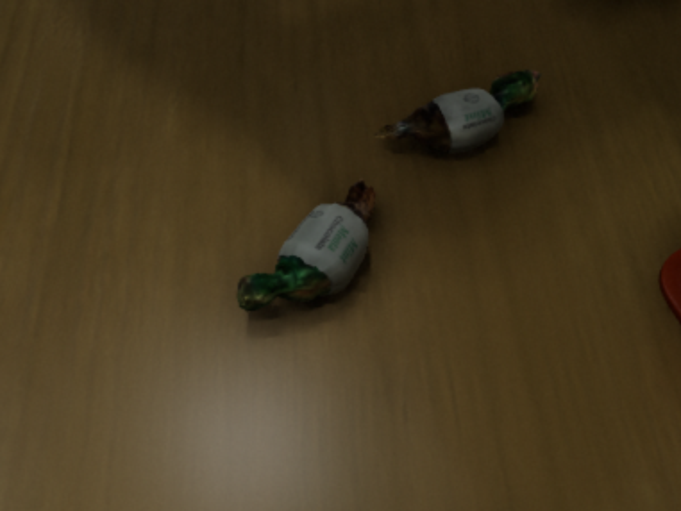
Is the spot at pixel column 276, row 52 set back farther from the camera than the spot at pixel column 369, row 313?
Yep.

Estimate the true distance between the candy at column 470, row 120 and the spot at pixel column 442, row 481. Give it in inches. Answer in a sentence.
The distance separating the candy at column 470, row 120 and the spot at pixel column 442, row 481 is roughly 4.5 in.

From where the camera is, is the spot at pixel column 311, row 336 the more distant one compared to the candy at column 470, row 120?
Nope.

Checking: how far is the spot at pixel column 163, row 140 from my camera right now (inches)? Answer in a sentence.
The spot at pixel column 163, row 140 lies at roughly 9.4 in from the camera.

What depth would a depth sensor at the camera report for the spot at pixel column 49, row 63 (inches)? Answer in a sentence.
From where the picture was taken, the spot at pixel column 49, row 63 is about 10.3 in away.

